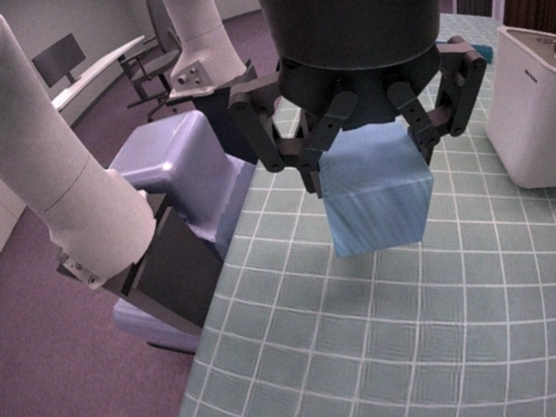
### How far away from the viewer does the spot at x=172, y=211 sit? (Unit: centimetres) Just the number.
41.9

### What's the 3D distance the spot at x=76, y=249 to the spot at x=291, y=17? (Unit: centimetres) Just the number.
36.0

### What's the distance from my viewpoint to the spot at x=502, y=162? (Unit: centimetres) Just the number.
28.8

